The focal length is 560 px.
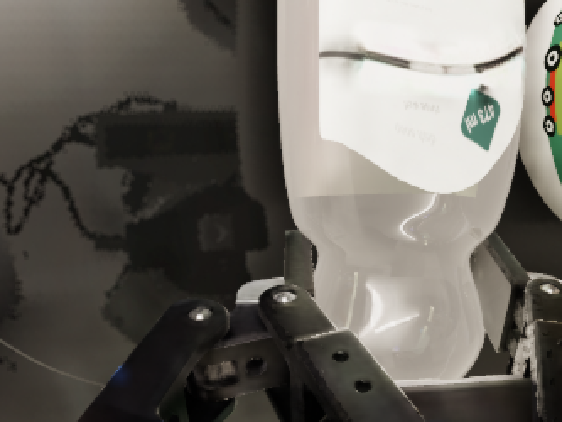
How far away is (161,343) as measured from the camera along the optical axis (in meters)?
0.108

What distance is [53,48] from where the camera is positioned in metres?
0.178

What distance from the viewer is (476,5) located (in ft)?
0.429

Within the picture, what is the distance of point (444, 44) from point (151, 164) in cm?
10.8

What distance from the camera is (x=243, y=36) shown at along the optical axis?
0.192m

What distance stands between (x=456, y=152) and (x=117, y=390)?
0.096m

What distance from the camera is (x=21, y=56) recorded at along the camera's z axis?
176 millimetres

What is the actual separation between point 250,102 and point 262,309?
9.6 centimetres

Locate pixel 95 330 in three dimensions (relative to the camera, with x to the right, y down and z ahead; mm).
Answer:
(-68, 43, 194)

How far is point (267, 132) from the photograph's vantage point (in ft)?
0.651

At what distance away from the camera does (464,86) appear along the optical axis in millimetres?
133

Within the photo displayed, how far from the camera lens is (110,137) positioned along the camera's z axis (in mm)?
187

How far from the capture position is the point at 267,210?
0.663ft

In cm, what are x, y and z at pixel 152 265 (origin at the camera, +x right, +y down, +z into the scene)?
(-4.6, 1.9, 19.6)

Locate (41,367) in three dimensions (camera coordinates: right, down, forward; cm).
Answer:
(-9.0, 5.8, 19.2)
